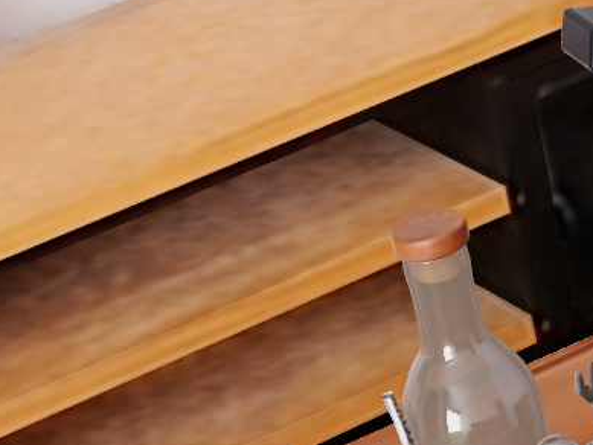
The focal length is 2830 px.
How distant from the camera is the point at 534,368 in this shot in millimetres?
1903

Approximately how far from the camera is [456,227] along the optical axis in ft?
4.63

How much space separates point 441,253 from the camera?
1409 mm

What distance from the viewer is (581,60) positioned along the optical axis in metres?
1.36

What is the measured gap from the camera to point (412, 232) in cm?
141.9
